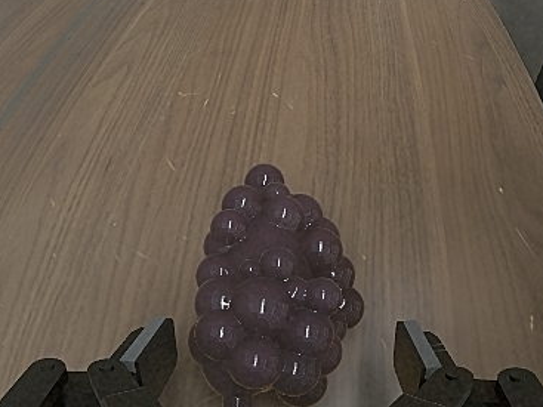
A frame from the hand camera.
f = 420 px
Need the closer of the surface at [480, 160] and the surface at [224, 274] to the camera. the surface at [224, 274]
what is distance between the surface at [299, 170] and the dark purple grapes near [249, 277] approximately 0.114 meters
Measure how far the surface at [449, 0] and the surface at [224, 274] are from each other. approximately 0.395 meters
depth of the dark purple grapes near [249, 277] approximately 0.167 meters
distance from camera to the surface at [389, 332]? approximately 0.201 meters
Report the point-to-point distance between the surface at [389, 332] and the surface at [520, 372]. approximately 0.104 meters
